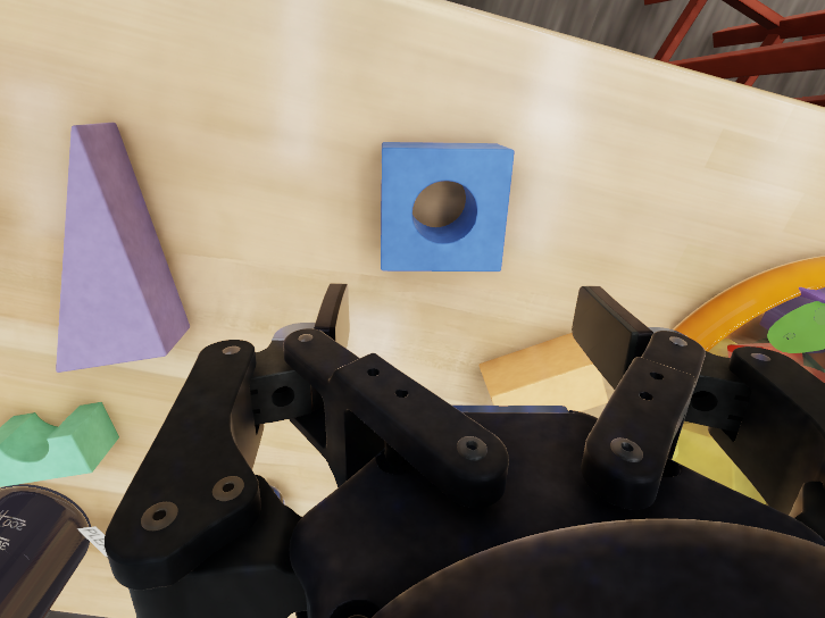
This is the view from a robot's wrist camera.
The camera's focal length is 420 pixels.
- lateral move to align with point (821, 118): Right: 24.7 centimeters
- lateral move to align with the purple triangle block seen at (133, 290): Left: 18.4 centimeters
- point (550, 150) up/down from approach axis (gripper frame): Up: 4.3 centimeters
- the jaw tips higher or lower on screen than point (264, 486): Higher
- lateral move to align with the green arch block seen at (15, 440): Left: 30.5 centimeters
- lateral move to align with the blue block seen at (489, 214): Right: 3.1 centimeters
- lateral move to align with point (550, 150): Right: 7.6 centimeters
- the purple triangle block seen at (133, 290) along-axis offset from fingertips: 7.8 centimeters
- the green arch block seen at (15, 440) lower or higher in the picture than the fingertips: Lower
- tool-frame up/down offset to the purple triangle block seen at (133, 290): Down: 3.6 centimeters
